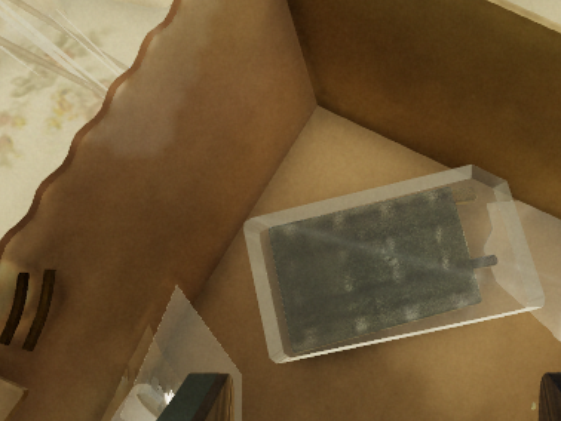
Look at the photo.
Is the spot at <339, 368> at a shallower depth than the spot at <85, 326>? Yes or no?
No.
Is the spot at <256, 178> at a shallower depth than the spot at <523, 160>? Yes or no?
No.
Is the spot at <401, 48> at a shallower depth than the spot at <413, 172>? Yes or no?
Yes.
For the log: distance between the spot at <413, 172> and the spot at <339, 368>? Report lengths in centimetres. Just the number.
7.5
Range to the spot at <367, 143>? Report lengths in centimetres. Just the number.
20.7
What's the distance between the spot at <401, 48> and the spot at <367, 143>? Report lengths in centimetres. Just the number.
6.1
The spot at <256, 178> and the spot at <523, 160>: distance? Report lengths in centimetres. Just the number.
9.1
